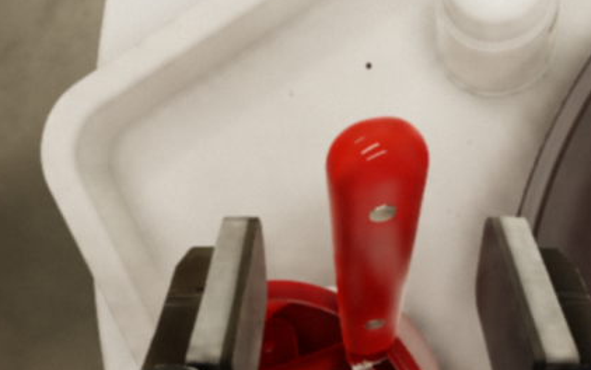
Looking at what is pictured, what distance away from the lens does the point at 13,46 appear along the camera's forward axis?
1.20 meters

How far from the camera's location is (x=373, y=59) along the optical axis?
27.8cm

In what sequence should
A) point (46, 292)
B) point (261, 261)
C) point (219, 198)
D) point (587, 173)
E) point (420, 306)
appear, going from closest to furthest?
point (261, 261)
point (587, 173)
point (420, 306)
point (219, 198)
point (46, 292)

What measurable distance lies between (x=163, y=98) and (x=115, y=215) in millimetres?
51

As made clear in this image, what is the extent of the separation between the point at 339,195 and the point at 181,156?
185 mm

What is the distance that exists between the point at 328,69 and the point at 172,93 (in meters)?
0.06

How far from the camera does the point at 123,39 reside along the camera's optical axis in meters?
0.31

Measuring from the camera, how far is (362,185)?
0.12 m

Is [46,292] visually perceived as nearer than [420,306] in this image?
No

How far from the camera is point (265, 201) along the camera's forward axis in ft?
0.94

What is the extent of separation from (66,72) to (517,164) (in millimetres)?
1023

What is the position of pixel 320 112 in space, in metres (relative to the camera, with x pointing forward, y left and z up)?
(0.282, -0.010, 0.028)

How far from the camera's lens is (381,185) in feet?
0.38

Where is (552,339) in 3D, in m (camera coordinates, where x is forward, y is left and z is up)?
(0.099, -0.037, -0.022)

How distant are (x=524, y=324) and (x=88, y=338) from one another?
109.3 centimetres

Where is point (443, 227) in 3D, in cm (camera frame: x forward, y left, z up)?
(26.6, -5.6, -1.6)

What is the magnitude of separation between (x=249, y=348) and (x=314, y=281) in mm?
166

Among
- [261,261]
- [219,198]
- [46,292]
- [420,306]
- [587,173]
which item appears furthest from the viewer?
[46,292]

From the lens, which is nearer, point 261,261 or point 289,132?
point 261,261

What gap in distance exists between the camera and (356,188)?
0.12 m

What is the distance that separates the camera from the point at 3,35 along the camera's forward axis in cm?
120.2

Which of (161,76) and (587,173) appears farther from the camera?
(161,76)

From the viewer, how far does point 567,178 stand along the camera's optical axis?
0.702 ft
